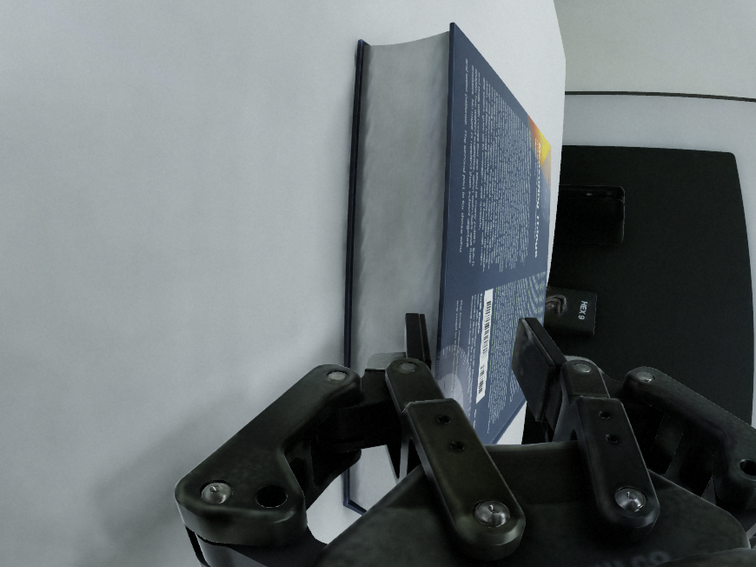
fingertip-to-point at column 396, row 122 distance: 0.087 m
fingertip approach distance the point at column 514, row 183: 0.097 m
the point at column 514, row 183 lateral offset from jaws: Right 0.039 m
the point at column 495, row 80 relative to gripper: Right 0.021 m / up 0.100 m / forward 0.070 m
